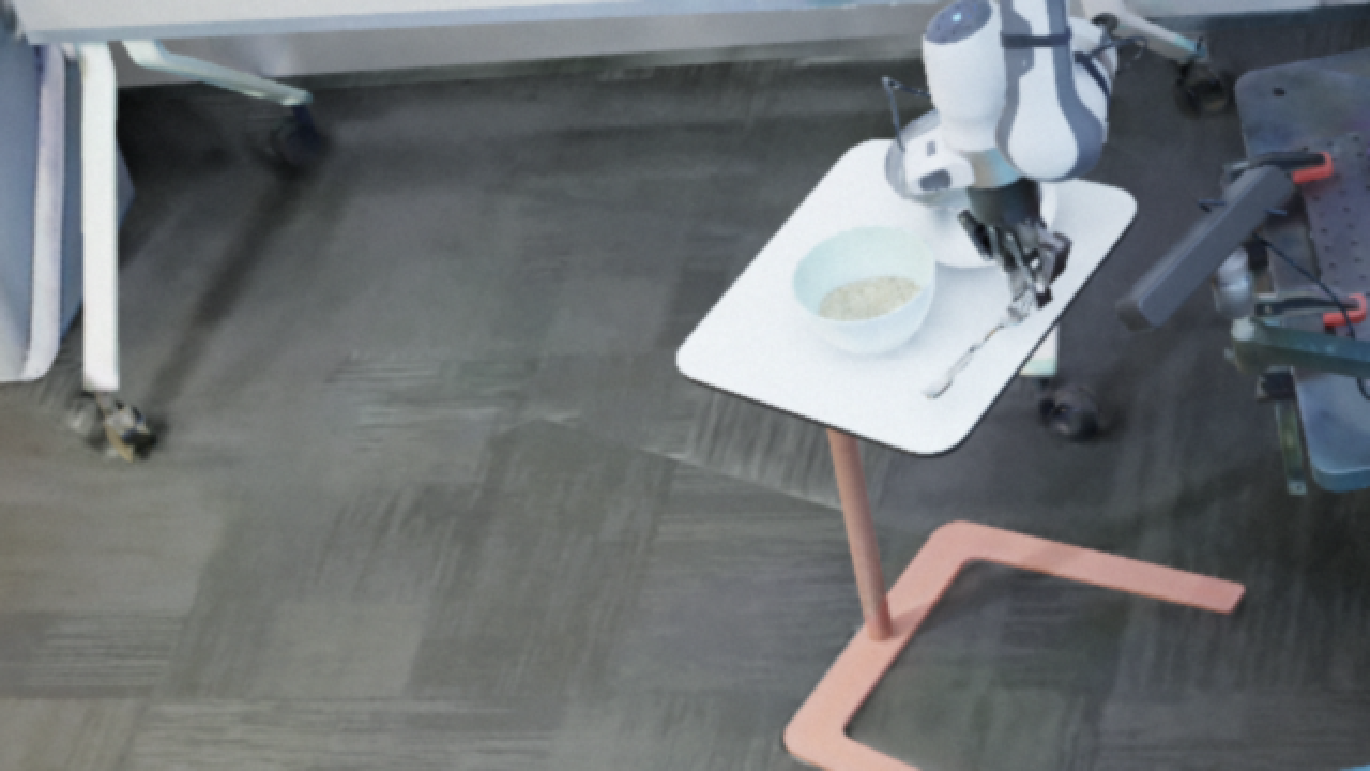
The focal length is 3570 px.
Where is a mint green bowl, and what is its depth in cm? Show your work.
Position in the image: (900, 260)
Endpoints: (790, 290), (932, 290)
Size in pixels = 932 - 790 = 142 px
Actual size ≈ 15.0 cm
Distance = focal length · actual size / size in pixels = 3570 · 15.0 / 142 = 377.1 cm
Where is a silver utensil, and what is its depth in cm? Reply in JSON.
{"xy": [1011, 313], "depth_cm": 360.1}
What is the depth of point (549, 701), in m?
4.30
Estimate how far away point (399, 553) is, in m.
4.55
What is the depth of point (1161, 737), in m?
4.02
